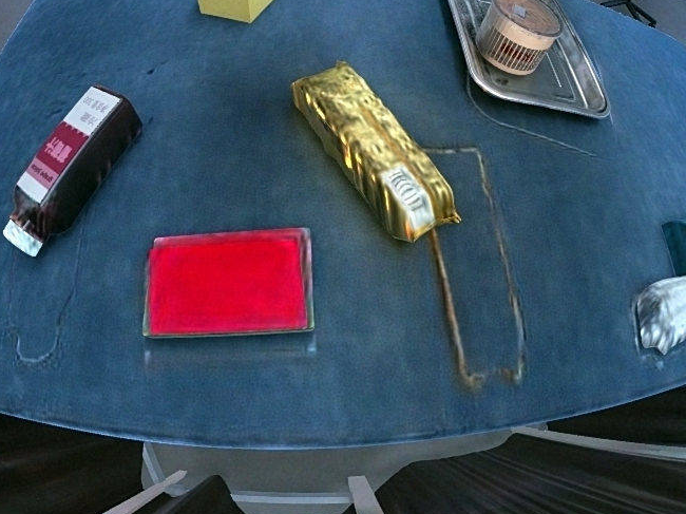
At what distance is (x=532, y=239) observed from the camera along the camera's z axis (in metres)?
0.303

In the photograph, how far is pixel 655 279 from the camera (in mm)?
302

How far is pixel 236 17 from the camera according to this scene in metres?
0.355

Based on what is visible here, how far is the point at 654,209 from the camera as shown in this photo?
328mm

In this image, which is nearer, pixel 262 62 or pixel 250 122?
pixel 250 122

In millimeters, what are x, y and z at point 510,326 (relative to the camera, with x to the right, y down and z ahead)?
(131, 55, 278)

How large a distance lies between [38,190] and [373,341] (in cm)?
28.4

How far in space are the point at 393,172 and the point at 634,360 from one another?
0.281 metres

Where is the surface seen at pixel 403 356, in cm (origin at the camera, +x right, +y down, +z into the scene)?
(4.3, 7.1, 26.7)

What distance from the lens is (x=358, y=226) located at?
0.294 meters

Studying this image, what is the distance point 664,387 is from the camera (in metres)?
0.269

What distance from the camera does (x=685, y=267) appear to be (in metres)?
0.292

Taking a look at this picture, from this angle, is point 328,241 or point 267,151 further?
point 267,151

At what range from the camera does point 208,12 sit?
1.172ft

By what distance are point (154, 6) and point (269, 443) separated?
0.488 metres

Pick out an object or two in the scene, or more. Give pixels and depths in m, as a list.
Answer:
- dark juice bottle (54, 186): 0.236 m
- red box (277, 286): 0.260 m
- short cylindrical jar (512, 59): 0.338 m
- gold snack package (395, 196): 0.256 m

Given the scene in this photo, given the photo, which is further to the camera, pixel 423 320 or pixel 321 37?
pixel 321 37

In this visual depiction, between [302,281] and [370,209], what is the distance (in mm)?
82
